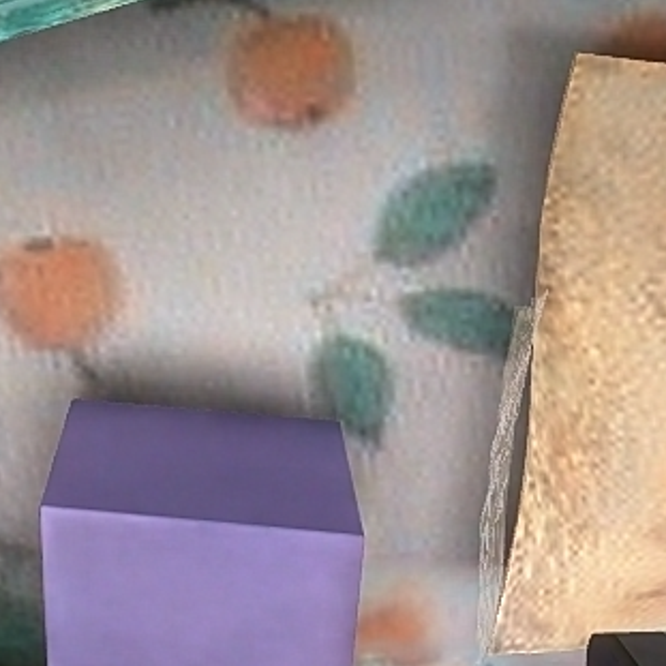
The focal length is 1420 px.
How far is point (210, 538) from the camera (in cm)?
23.0
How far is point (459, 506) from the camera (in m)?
0.28
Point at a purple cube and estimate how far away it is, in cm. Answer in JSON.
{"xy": [180, 637], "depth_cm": 23.6}
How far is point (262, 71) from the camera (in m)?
0.26
